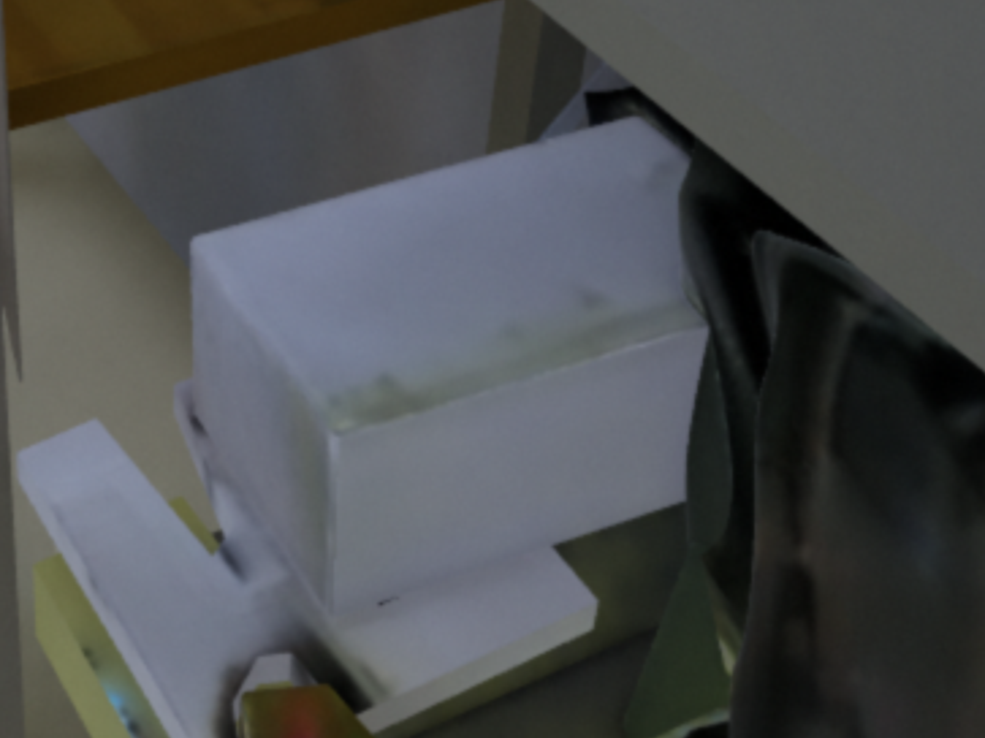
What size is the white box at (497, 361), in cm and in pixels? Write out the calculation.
Real size ≈ 26.2 cm
Edges: (212, 441), (694, 307)
Size in pixels = √((694 - 212)² + (441 - 307)²) = 500 px
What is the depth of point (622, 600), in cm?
117.9
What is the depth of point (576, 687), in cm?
117.5
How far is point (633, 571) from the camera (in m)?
1.167
